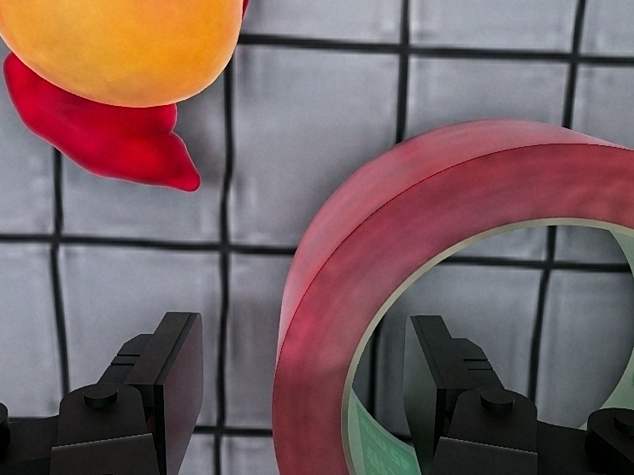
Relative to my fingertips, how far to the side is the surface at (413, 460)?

About 1in to the right, I think.

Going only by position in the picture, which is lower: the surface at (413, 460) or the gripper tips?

In the picture, the surface at (413, 460) appears lower than the gripper tips.

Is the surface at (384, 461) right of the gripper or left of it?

Right, that's it.

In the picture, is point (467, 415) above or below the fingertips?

Point (467, 415) appears below the fingertips in the picture.

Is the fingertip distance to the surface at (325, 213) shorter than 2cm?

No.

